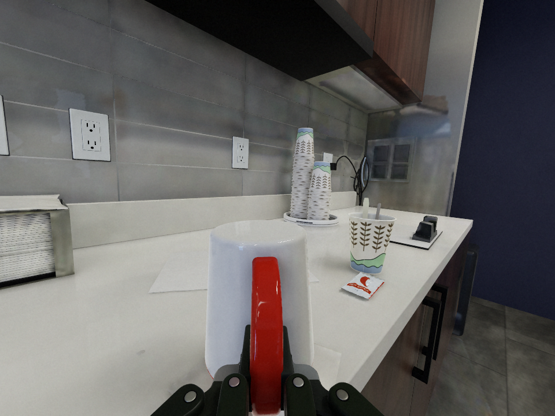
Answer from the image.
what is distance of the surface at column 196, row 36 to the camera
0.661 metres, roughly.

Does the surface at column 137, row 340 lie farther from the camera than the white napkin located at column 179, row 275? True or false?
false

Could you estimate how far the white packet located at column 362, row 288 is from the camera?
Somewhere near 0.381 metres.

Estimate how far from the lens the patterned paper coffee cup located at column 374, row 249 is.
Looks like 0.447 metres.

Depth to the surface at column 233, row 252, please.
The camera is 0.149 metres from the surface at column 233, row 252.

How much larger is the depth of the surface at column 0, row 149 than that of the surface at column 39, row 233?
by 0.060 metres

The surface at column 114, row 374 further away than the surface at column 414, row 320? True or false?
false

